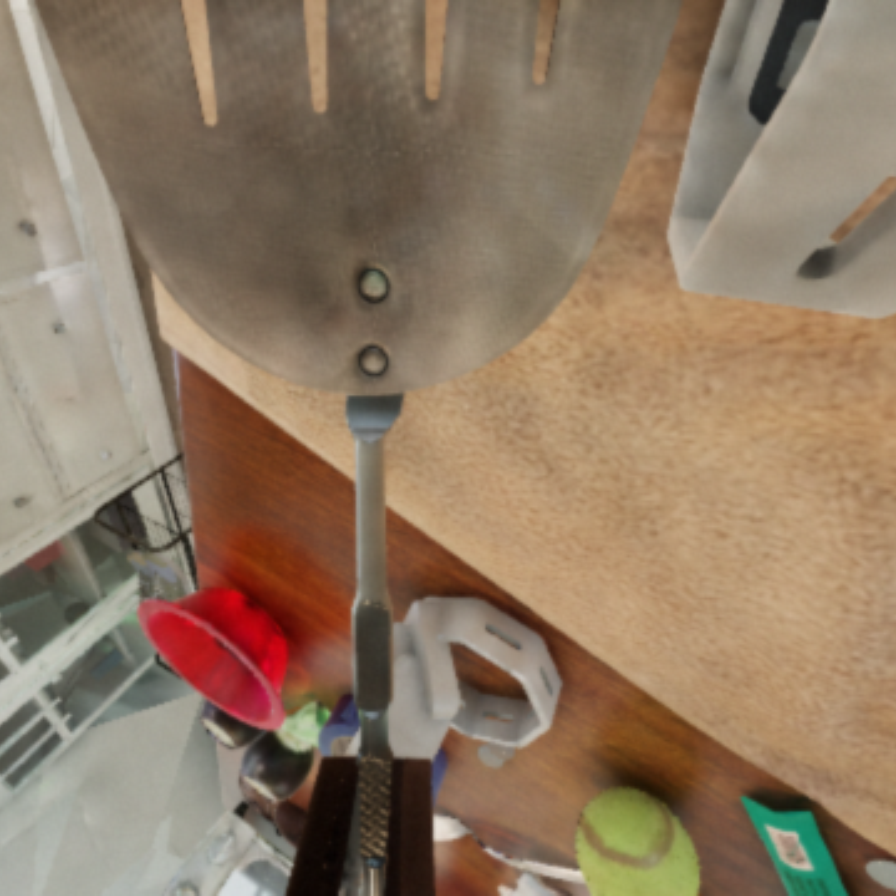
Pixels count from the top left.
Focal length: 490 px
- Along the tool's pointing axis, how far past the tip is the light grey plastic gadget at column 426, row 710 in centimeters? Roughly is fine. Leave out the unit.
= 13
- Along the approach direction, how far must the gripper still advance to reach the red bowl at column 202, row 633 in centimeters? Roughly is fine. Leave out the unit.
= 32
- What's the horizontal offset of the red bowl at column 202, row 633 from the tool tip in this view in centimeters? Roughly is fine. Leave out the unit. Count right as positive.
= -19
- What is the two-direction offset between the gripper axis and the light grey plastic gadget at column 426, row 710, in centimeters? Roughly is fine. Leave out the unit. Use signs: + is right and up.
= 1, -10
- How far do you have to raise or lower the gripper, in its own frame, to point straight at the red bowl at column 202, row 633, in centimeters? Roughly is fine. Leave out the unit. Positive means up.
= -19
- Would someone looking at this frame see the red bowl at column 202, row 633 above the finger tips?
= yes
